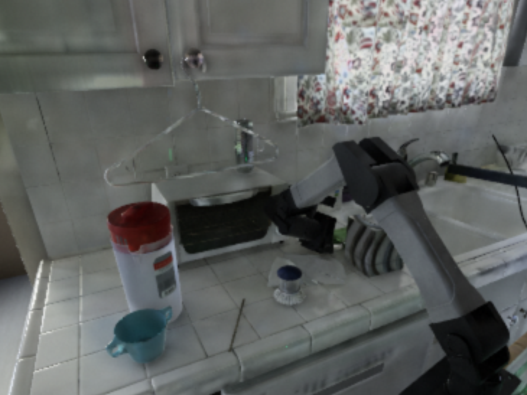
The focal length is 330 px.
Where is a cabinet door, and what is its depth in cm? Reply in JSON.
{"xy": [233, 0], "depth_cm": 67.9}
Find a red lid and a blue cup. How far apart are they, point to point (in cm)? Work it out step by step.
Red lid: pixel (139, 229), depth ~ 61.4 cm
Blue cup: pixel (147, 335), depth ~ 68.5 cm
Offset in the image plane ~ 21.5 cm
Depth offset = 68.5 - 61.4 = 7.1 cm
Distance = sqrt(offset in the image plane**2 + depth offset**2) = sqrt(21.5**2 + 7.1**2) = 22.6 cm
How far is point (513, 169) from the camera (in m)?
1.670
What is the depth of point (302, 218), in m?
0.826
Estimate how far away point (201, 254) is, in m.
0.932
